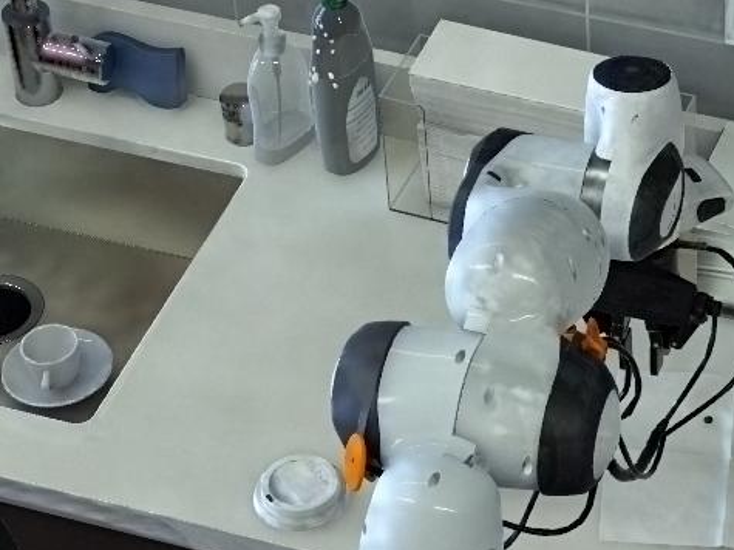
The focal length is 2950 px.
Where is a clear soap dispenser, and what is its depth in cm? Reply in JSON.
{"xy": [275, 95], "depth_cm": 310.8}
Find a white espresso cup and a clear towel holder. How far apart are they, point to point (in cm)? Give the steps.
White espresso cup: at (57, 343), depth ≈ 320.1 cm
Clear towel holder: at (396, 104), depth ≈ 300.9 cm
Gap across the image ≈ 44.8 cm
Depth gap = 320.1 − 300.9 = 19.2 cm
Straight-line distance = √(gap across the image² + depth gap²) = √(44.8² + 19.2²) = 48.7 cm
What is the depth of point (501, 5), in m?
3.045
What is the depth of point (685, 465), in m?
2.852
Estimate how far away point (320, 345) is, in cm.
298.4
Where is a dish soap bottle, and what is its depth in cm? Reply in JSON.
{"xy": [345, 133], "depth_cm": 311.3}
